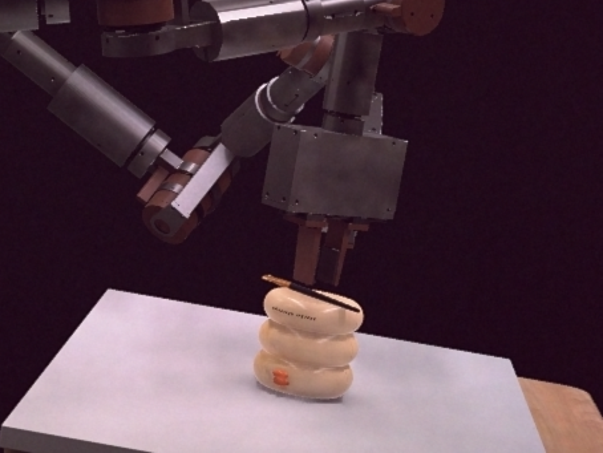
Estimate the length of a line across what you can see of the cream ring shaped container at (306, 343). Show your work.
Physical span: about 10.3 cm
Opposite edges: (257, 334), (357, 352)
Span in pixels = sqrt((357 - 257)^2 + (352 - 334)^2) = 102 px
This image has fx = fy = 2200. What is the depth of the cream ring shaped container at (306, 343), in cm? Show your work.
Depth = focal length * physical span / span in pixels = 2200 * 10.3 / 102 = 222.2 cm
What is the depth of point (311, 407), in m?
2.19
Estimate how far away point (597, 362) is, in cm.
349.5
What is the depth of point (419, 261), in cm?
349.8
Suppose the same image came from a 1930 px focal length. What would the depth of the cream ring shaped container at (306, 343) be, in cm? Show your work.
Depth = focal length * physical span / span in pixels = 1930 * 10.3 / 102 = 194.9 cm
